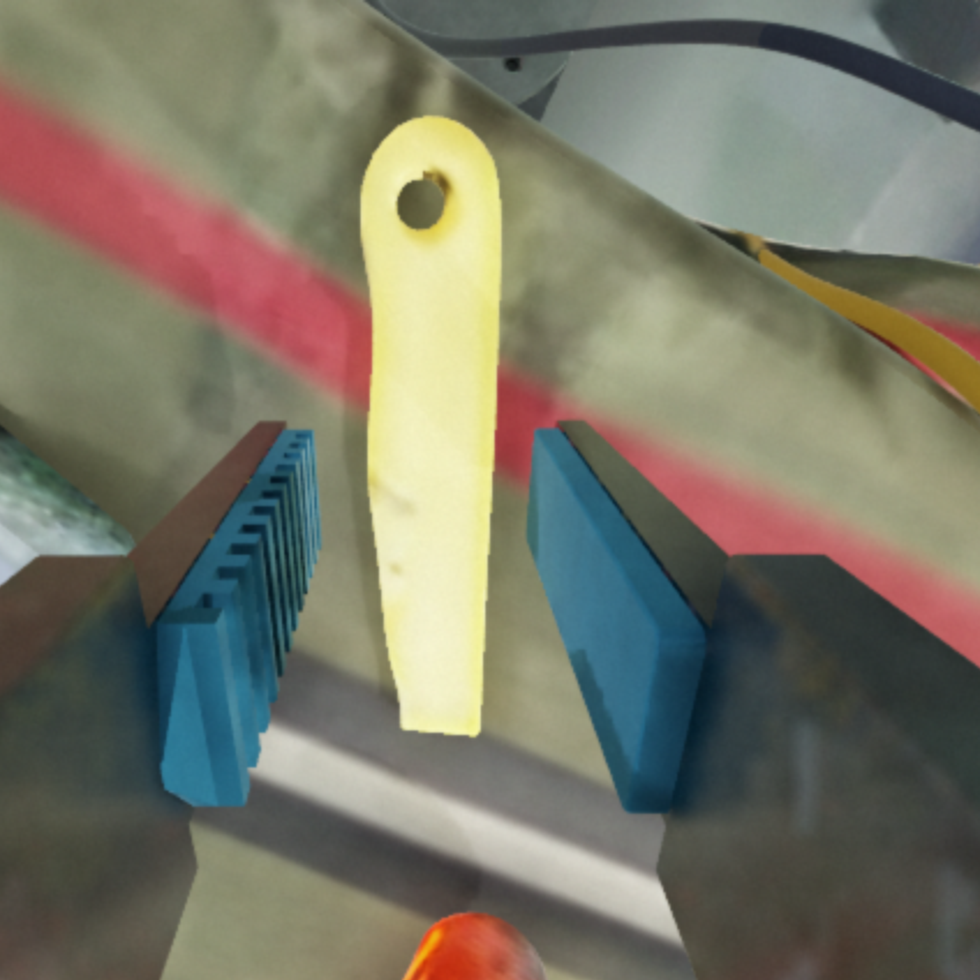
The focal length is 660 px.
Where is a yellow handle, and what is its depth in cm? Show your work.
Position in the image: (442, 495)
Edges: (431, 115), (431, 732)
Apparent size = 732 - 115 = 617 px
True size ≈ 8.7 cm
Distance from the camera = focal length · true size / apparent size = 660 · 8.7 / 617 = 9.3 cm
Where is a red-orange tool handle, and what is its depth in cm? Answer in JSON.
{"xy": [486, 978], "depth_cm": 10.2}
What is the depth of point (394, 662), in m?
0.105
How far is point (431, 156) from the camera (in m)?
0.085
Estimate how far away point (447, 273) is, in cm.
8.9
